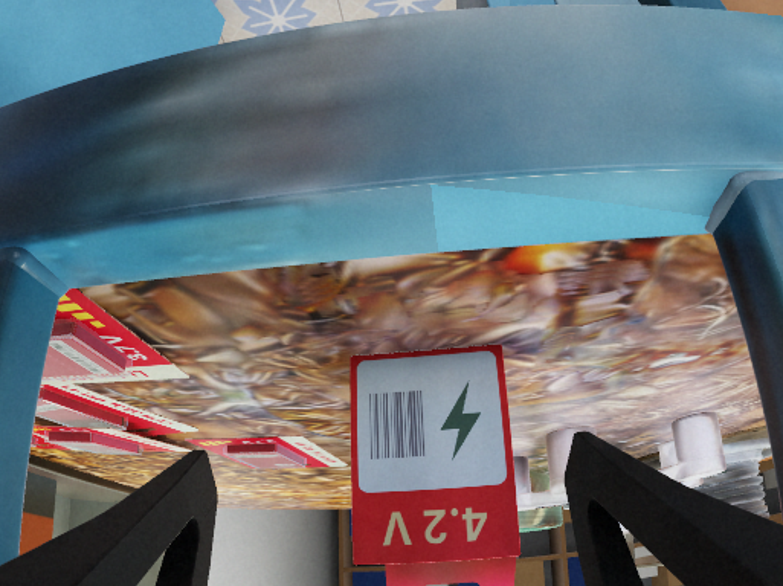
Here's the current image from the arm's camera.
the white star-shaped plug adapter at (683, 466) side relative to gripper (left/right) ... Right
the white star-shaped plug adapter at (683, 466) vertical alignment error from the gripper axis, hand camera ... 161 mm down
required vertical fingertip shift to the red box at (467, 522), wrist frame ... 60 mm down
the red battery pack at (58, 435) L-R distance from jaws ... 187 mm left
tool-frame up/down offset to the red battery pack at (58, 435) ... 112 mm down
